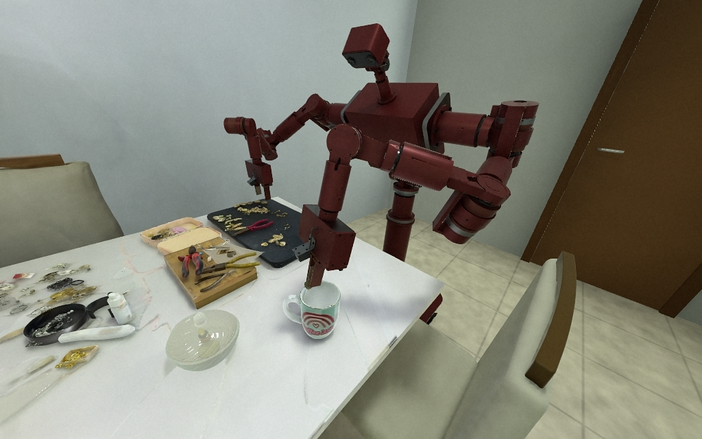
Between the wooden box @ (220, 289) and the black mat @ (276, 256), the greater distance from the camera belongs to the black mat.
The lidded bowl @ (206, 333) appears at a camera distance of 17 inches.
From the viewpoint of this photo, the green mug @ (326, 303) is 22 inches away.
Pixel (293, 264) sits 30 inches from the camera.
